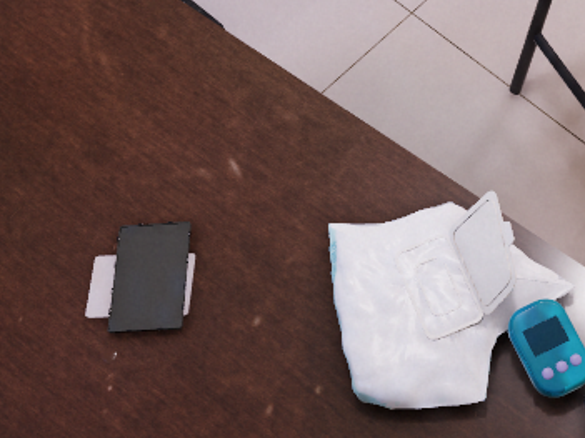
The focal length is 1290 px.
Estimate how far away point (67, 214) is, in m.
1.11
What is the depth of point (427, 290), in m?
1.02
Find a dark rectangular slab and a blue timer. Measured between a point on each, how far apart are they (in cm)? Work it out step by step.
Dark rectangular slab: at (145, 277), depth ≈ 107.3 cm
Blue timer: at (532, 330), depth ≈ 99.0 cm
Difference across the image ≈ 31.9 cm
Depth difference = 107.3 - 99.0 = 8.3 cm
Total distance = sqrt(difference across the image^2 + depth difference^2) = sqrt(31.9^2 + 8.3^2) = 33.0 cm
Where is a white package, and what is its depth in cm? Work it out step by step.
Pixel: (435, 277)
Opposite edges: (340, 325), (568, 280)
Apparent size = sqrt((568 - 340)^2 + (325 - 280)^2) = 232 px
Actual size ≈ 18.3 cm
Depth = focal length * actual size / apparent size = 1290 * 18.3 / 232 = 101.8 cm
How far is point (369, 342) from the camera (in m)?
1.00
